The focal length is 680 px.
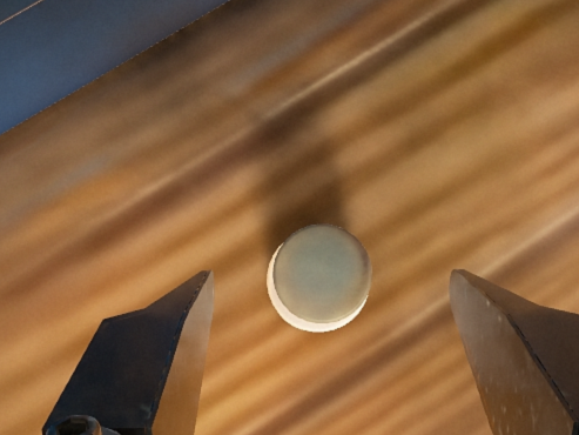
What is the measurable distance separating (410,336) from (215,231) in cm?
6.0

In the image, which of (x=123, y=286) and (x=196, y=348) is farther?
(x=123, y=286)

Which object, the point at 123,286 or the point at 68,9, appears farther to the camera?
the point at 123,286

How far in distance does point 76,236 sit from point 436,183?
0.327 feet

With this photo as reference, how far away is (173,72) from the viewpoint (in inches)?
7.62

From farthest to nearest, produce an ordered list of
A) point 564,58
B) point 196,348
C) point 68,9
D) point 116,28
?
point 564,58 → point 116,28 → point 68,9 → point 196,348

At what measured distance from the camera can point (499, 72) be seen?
0.194 metres

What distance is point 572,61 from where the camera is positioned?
19.4 cm

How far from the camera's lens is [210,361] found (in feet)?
0.592

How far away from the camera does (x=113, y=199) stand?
188 mm

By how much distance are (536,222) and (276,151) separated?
0.246 feet

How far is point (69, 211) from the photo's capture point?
187 millimetres

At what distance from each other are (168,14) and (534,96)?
104 mm

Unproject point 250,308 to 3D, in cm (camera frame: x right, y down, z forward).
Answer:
(-1.0, 2.5, 18.3)

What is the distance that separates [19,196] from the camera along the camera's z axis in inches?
7.39

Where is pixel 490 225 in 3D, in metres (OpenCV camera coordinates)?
(0.056, 0.002, 0.187)

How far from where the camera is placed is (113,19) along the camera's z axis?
0.544 ft

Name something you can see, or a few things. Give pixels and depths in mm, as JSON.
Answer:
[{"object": "small vial", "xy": [335, 270], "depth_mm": 132}]
